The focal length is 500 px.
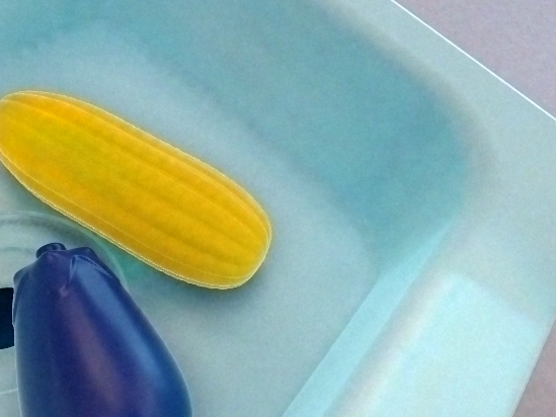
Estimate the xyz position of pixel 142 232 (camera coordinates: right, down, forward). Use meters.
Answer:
(-0.035, 0.006, 0.129)

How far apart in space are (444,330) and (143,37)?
0.157 metres

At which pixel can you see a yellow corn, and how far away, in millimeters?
(100, 179), 129 millimeters

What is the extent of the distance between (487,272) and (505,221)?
1.6 centimetres

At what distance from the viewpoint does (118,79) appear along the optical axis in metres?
0.186

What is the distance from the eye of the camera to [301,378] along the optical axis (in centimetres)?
14.4

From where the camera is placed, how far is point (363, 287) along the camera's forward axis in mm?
165

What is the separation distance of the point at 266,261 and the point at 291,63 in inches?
2.51

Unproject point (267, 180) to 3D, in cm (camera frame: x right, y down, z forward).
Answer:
(-0.4, -1.0, 17.8)

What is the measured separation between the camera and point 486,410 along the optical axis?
9.2 cm

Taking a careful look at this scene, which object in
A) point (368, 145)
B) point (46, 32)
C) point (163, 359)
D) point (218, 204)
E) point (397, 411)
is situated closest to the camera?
point (397, 411)

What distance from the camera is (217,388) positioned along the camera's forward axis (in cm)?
13.9

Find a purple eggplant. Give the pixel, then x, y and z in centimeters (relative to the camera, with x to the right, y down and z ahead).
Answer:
(80, 370), at (-4.0, 3.3, 9.9)

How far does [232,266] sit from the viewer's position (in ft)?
0.431

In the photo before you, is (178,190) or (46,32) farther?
(46,32)

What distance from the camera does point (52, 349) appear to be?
0.102m

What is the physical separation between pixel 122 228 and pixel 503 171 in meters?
0.098

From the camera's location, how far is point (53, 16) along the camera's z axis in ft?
0.612

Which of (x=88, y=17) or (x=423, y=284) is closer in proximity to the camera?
(x=423, y=284)
